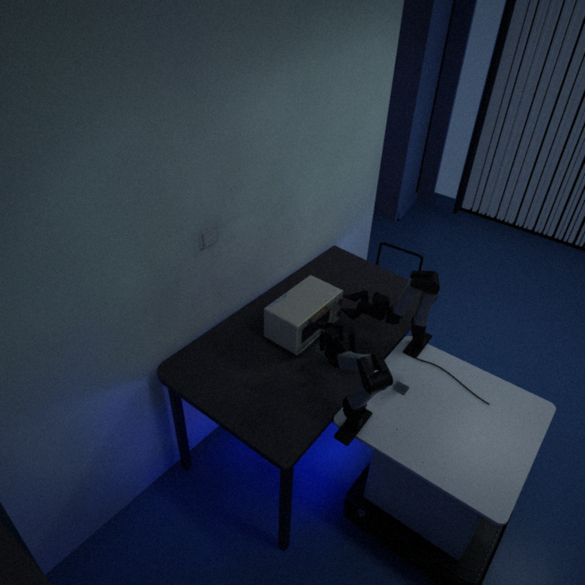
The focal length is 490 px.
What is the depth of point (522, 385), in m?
3.238
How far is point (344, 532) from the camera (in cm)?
242.9
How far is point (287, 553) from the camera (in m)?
2.340
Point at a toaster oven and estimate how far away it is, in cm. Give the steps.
Pixel: (289, 316)
Endpoints: (272, 340), (332, 285)
Size in pixels = sqrt((332 - 272)^2 + (340 - 285)^2) = 81 px
Real size: about 40.0 cm
Distance = focal length * real size / size in pixels = 490 * 40.0 / 81 = 242.0 cm
